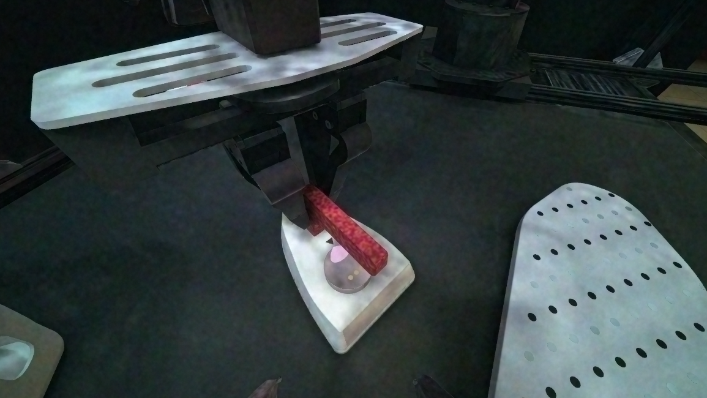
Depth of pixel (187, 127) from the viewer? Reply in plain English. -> I'd estimate 81 millimeters.
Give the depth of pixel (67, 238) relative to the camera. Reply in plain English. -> The camera is 215 millimeters from pixel (67, 238).
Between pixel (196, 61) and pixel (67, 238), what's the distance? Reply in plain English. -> My estimate is 250 millimeters.
